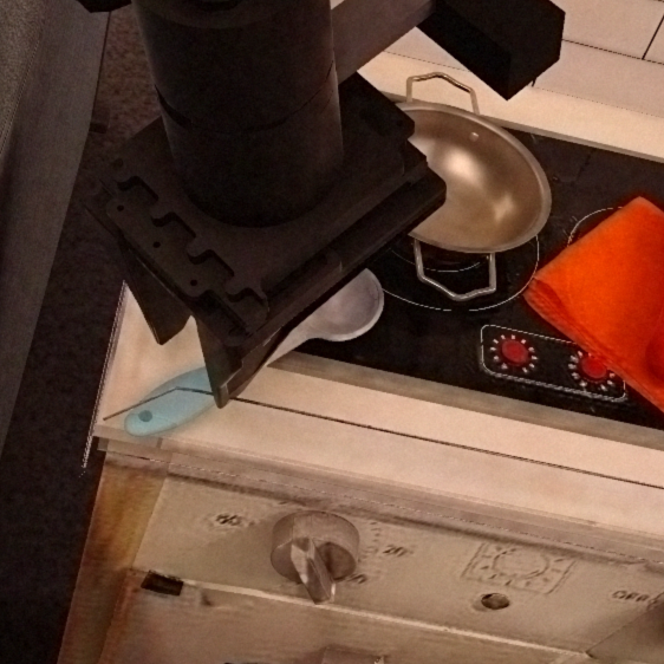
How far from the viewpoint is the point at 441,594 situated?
66.3cm

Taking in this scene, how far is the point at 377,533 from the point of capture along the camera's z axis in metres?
0.63

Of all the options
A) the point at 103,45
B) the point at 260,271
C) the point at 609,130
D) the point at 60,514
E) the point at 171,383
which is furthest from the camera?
the point at 103,45

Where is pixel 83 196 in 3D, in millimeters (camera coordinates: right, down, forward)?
(-268, -145, 1535)

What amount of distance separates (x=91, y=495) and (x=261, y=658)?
616mm

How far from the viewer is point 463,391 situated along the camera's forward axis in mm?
619

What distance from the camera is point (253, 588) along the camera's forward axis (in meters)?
0.67

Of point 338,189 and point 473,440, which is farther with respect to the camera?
point 473,440

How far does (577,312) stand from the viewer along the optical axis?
0.66m

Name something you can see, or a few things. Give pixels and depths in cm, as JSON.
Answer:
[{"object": "wok", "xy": [474, 226], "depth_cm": 68.6}, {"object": "oven knob", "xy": [332, 552], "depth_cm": 61.6}]

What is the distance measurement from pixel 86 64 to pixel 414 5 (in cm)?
87.9

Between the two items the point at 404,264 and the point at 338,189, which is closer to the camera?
the point at 338,189

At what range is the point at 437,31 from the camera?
48.9cm

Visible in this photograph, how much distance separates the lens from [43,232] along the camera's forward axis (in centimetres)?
120.7

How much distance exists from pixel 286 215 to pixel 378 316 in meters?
0.15

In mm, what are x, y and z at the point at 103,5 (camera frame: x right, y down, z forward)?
(-71, -101, 439)

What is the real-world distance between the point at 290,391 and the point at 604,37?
28.4cm

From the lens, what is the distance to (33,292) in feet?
4.12
